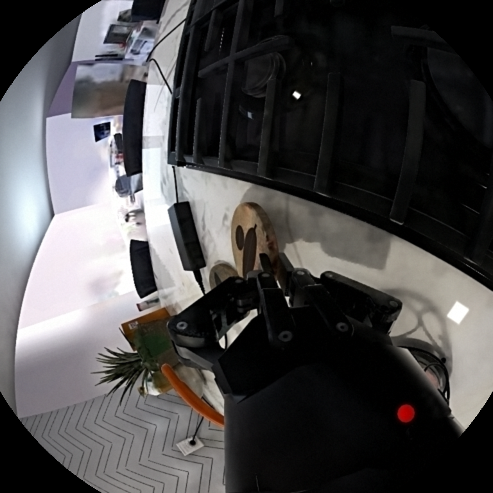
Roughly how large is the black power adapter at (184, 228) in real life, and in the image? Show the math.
Physical size ≈ 12.4 cm
Edge pixels: (177, 202), (195, 270)
Apparent size = √((195 - 177)² + (270 - 202)²) = 70 px
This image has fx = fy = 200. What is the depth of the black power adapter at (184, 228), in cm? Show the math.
Depth = focal length · physical size / apparent size = 200 · 12.4 / 70 = 35.4 cm
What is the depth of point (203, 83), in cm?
23.4
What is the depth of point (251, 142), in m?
0.226
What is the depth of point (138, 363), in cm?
50.2
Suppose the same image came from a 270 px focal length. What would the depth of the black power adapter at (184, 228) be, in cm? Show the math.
Depth = focal length · physical size / apparent size = 270 · 12.4 / 70 = 47.8 cm
